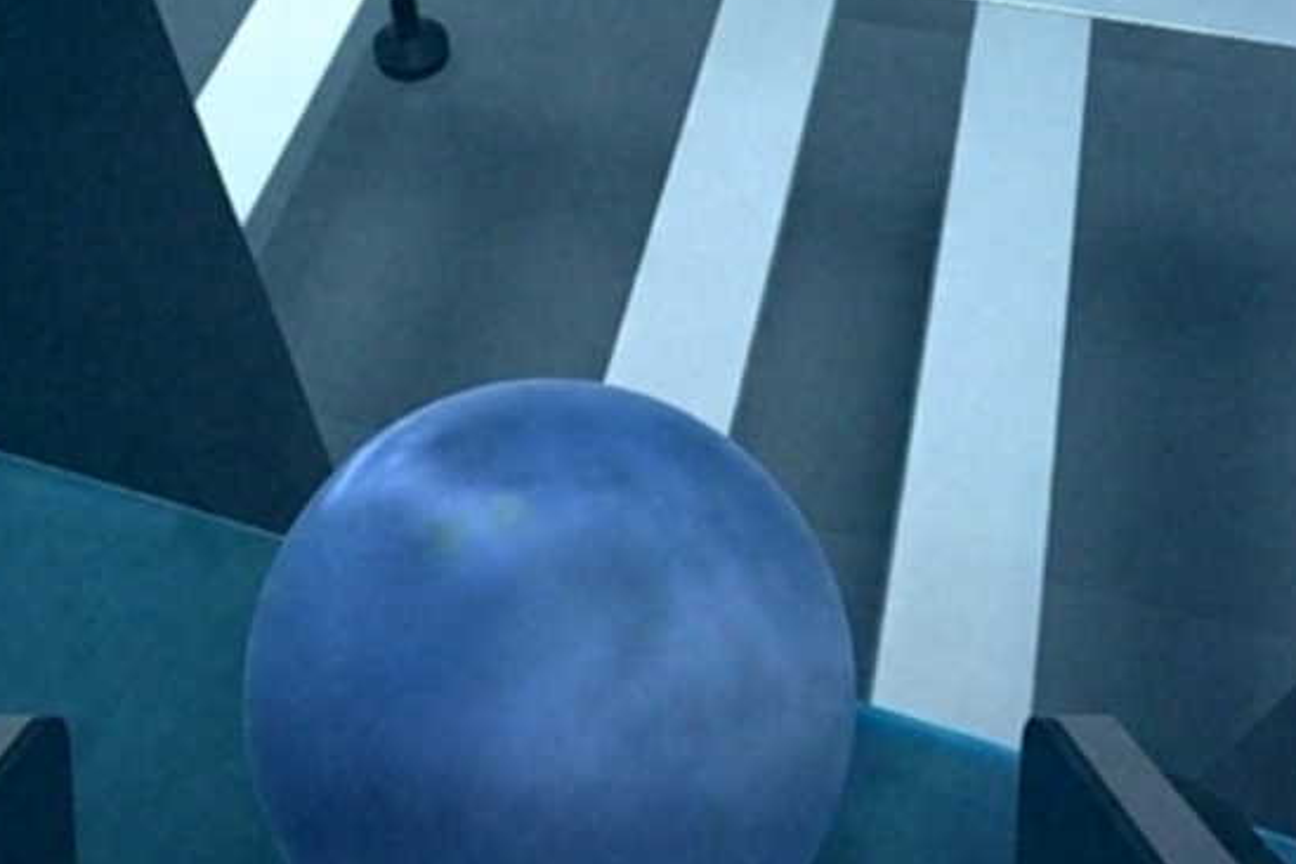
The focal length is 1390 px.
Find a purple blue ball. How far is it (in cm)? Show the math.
Position in the image: (522, 567)
Opposite edges: (246, 662), (854, 662)
Span in pixels = 854 - 246 = 608 px
Real span ~ 5.7 cm
Depth = focal length * real span / span in pixels = 1390 * 5.7 / 608 = 13.0 cm
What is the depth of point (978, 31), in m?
0.99
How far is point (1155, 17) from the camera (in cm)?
98.8
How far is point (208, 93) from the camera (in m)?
0.99
